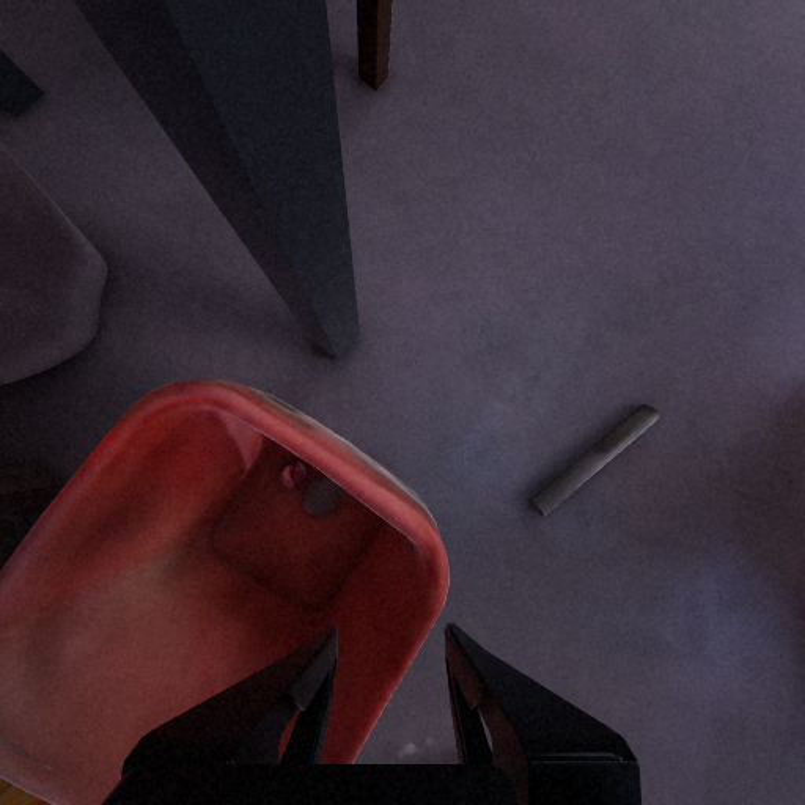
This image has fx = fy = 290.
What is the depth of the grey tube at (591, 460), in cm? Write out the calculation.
Real span ≈ 20.6 cm
Opposite edges: (533, 509), (654, 408)
Span in the image = √((654 - 533)² + (509 - 408)²) = 158 px
Distance = focal length · real span / span in the image = 290 · 20.6 / 158 = 37.8 cm
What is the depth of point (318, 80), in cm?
8.7
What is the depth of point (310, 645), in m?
0.101
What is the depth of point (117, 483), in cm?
15.8
